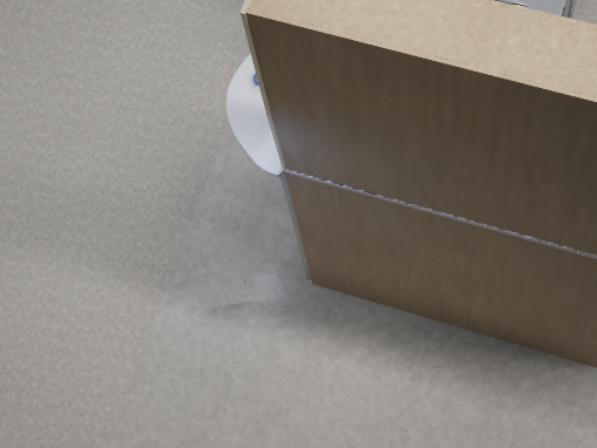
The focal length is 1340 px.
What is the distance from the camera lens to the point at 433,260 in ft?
7.552

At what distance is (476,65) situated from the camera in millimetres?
1619

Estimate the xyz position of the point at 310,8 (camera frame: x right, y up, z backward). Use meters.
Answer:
(0.015, 0.268, -1.668)

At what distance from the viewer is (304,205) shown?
2261 millimetres

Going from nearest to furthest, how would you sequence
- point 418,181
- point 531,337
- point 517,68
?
point 517,68
point 418,181
point 531,337

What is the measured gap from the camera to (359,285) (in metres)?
2.575

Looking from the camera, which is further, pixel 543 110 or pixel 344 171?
pixel 344 171

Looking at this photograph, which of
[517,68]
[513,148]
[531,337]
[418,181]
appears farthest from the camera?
[531,337]

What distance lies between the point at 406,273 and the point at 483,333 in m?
0.273

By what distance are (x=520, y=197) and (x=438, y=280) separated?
0.492 metres

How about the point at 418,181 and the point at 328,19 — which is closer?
the point at 328,19

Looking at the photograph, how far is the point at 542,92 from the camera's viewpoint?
1609 millimetres

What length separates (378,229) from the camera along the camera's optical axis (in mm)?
2247

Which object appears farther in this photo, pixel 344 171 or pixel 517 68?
pixel 344 171

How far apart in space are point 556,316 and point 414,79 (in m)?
0.810

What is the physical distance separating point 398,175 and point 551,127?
0.360 m

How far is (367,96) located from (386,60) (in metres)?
0.121

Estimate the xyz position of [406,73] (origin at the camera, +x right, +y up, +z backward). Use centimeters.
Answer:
(13.6, 18.9, -168.2)

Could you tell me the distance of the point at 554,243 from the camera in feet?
6.705

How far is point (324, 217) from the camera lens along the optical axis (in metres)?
2.282

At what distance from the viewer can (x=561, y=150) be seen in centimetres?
174.0

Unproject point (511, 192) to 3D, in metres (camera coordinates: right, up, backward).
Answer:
(0.306, 0.045, -1.919)

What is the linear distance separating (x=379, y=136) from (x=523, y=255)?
1.262 ft
